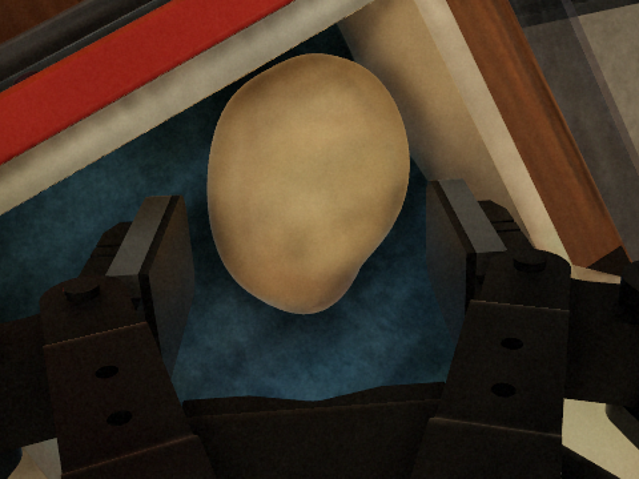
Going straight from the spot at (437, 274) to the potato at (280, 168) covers 3.7 cm.
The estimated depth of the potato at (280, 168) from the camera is 15.0 cm.
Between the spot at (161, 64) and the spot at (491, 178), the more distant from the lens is the spot at (491, 178).
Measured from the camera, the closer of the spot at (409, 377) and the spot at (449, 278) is the spot at (449, 278).
